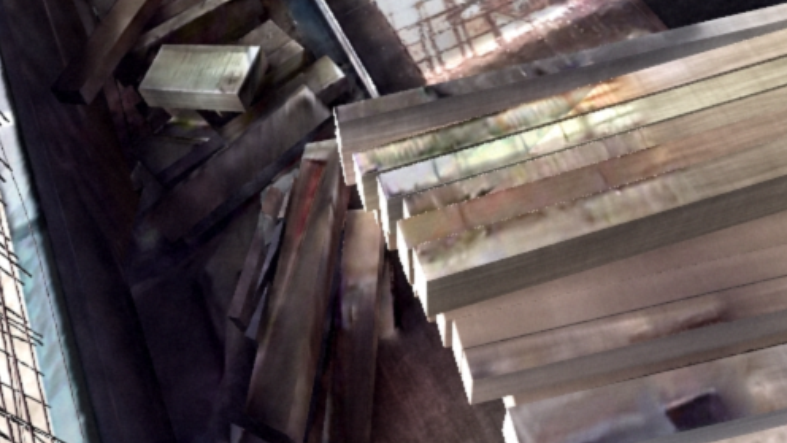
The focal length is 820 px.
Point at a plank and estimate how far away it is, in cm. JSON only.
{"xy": [437, 148], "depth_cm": 68.6}
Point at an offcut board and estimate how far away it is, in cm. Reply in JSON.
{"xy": [321, 184], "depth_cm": 88.3}
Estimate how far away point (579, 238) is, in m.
0.624
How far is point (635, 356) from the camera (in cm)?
66.2
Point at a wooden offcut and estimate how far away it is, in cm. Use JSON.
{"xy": [295, 56], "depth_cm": 97.2}
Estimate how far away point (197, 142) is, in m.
0.937
